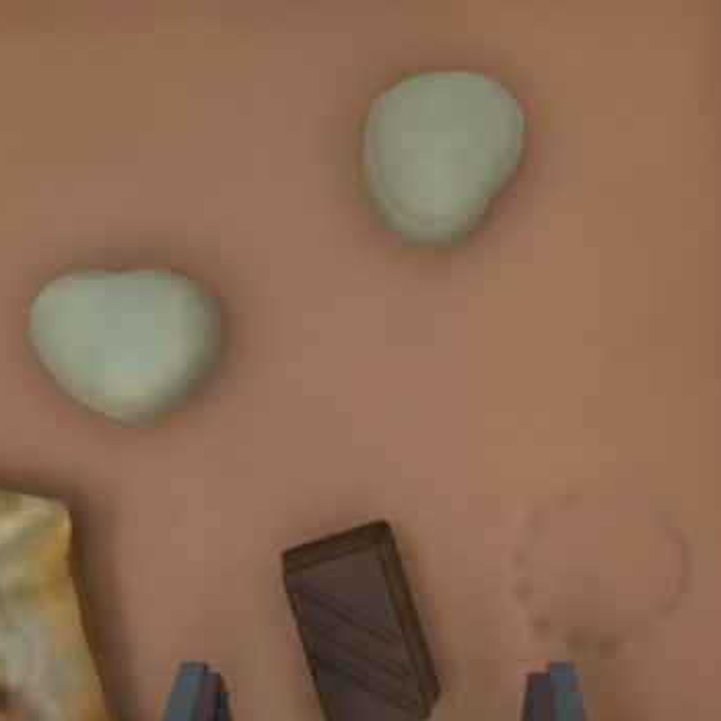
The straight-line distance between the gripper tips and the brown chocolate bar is 22 mm.
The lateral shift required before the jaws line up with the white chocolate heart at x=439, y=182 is 10 mm to the right.
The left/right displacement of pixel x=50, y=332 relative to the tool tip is 60 mm to the left.
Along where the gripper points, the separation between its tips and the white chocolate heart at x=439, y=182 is 72 mm.
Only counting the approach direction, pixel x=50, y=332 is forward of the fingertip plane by 54 mm.
